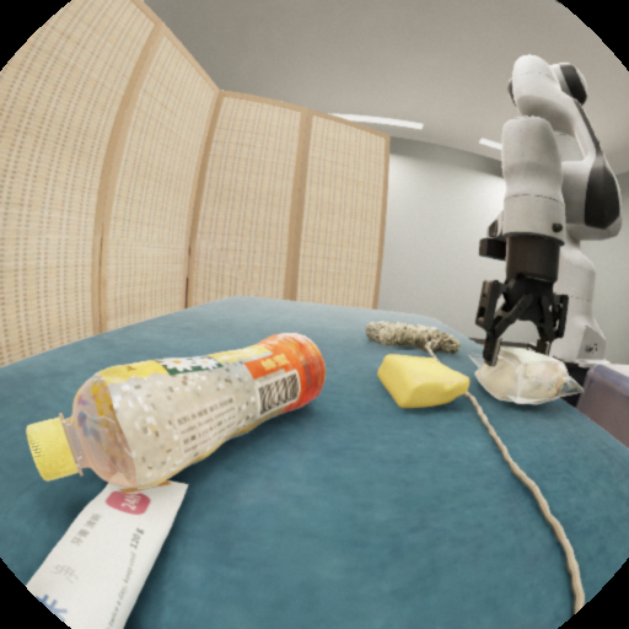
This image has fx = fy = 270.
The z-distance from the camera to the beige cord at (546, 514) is 9.0 cm.
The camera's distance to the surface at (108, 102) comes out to 43.0 cm.
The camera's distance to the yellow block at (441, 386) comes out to 23.9 cm.
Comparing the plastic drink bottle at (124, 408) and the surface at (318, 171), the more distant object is the surface at (318, 171).
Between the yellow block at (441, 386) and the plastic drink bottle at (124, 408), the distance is 25.3 cm.
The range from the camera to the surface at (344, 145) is 123.2 cm.
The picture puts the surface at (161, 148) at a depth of 72.7 cm.
